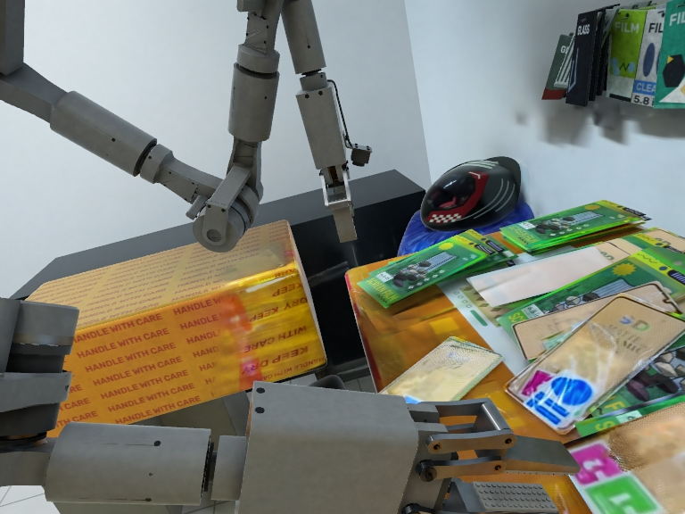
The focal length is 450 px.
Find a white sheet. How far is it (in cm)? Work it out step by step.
Location: (556, 269)
Endpoints: (479, 292), (609, 259)
Size in the image = √((609 − 479)² + (292 − 259)²) = 134 px
Real size ≈ 17.0 cm
Depth = focal length × real size / size in the image = 450 × 17.0 / 134 = 57.1 cm
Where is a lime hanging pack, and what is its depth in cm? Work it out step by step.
Location: (626, 60)
Endpoints: (614, 98), (631, 9)
Size in the image = √((631 − 614)² + (98 − 9)²) = 91 px
Real size ≈ 18.8 cm
Depth = focal length × real size / size in the image = 450 × 18.8 / 91 = 93.0 cm
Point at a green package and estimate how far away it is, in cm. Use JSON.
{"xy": [407, 278], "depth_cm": 65.7}
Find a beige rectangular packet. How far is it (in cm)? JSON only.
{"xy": [560, 394], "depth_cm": 41.5}
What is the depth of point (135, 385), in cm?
130.5
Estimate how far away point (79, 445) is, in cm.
23.7
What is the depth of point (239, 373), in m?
1.349
